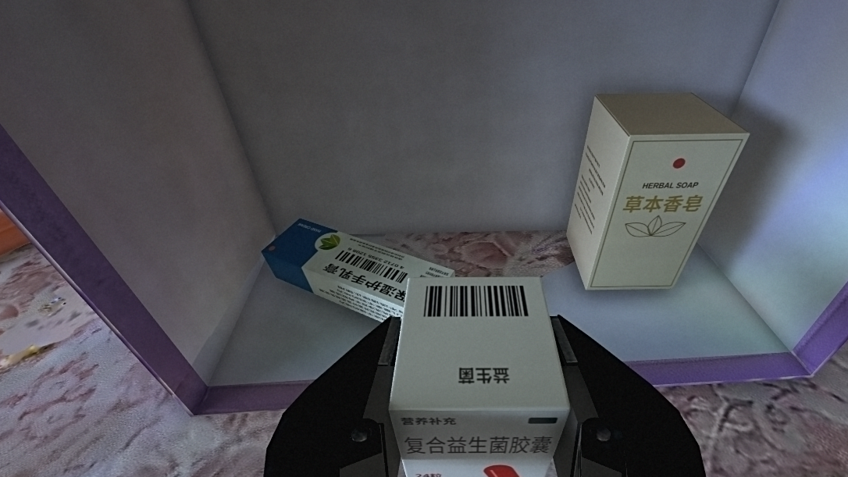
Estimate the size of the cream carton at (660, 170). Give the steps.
Real size ≈ 10.7 cm
Endpoints: (636, 289), (676, 93)
Apparent size = sqrt((676 - 636)^2 + (289 - 93)^2) = 200 px
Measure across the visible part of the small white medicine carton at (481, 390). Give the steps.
Real size ≈ 4.0 cm
Endpoints: (391, 391), (566, 390)
Apparent size = sqrt((566 - 391)^2 + (391 - 390)^2) = 175 px
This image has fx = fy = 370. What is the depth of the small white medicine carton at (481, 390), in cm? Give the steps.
Distance = focal length * real size / apparent size = 370 * 4.0 / 175 = 8.5 cm
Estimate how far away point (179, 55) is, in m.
0.175
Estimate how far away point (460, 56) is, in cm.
19.7
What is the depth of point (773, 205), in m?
0.193
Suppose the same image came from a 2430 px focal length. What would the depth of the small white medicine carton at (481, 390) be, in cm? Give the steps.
Distance = focal length * real size / apparent size = 2430 * 4.0 / 175 = 55.5 cm
